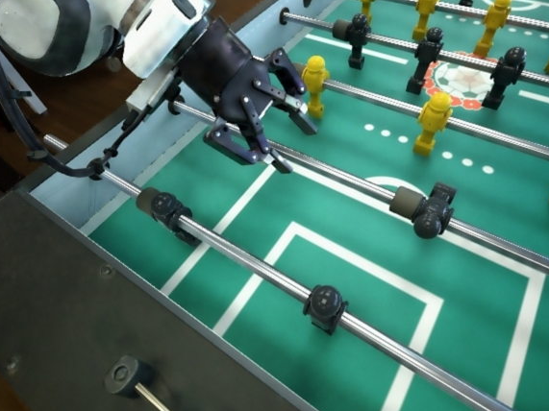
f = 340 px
I want to know how far the foosball rod @ (432, 120) is from the camera.
A. 0.199 meters B. 0.432 meters
Answer: B
I want to know how far pixel (346, 374) is from the camera.
A. 0.205 meters B. 0.352 meters
Answer: B
I want to know how far pixel (213, 380) is from the camera.
A. 0.178 meters B. 0.258 meters C. 0.374 meters
Answer: B
I want to know how far pixel (115, 389) is from the camera.
A. 0.229 meters B. 0.436 meters
Answer: A
I want to know how far pixel (465, 345) is from the camera.
A. 0.248 meters B. 0.356 meters
Answer: B
I want to know how far pixel (327, 116) is from the camera.
A. 1.052 meters B. 0.578 meters C. 0.318 meters
Answer: B
How far off is the foosball rod @ (432, 120) from pixel (213, 380)?
A. 0.249 meters B. 0.159 meters C. 0.102 meters D. 0.390 meters
Answer: D
Estimate the distance from the camera to pixel (539, 360).
A. 0.160 meters B. 0.234 meters C. 0.499 meters D. 0.342 meters
Answer: D
